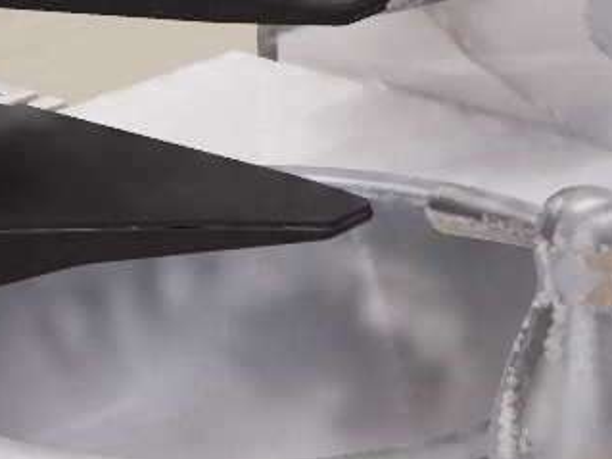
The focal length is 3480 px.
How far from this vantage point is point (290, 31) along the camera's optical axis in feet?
2.55

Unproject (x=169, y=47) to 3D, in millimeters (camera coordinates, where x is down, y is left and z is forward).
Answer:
(-62, 46, 1182)

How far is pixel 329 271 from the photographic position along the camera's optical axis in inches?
27.78

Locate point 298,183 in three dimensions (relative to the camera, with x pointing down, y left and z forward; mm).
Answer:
(-7, 1, 522)

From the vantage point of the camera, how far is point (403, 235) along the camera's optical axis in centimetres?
69.9

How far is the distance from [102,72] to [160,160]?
630 mm

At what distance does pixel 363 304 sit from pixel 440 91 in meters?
0.07

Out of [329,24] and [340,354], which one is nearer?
[329,24]

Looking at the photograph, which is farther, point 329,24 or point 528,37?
point 528,37

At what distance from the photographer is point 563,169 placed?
2.339 ft

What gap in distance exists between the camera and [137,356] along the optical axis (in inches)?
27.70

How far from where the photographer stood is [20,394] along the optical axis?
68.9cm

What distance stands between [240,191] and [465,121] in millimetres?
228

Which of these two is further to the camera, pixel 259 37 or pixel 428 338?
pixel 259 37

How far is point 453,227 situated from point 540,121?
0.696 ft

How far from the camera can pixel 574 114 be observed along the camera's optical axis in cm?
72.8

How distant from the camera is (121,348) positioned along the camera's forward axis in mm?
703
